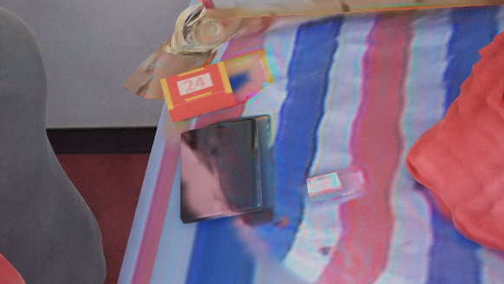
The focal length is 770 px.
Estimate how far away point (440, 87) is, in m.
0.972
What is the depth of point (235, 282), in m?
0.881
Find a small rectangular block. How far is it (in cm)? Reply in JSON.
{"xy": [334, 186], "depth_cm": 90.2}
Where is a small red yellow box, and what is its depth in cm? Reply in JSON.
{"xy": [194, 89], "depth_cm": 102.7}
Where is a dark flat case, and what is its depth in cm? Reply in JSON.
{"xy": [232, 163], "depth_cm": 96.7}
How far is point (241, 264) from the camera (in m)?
0.893
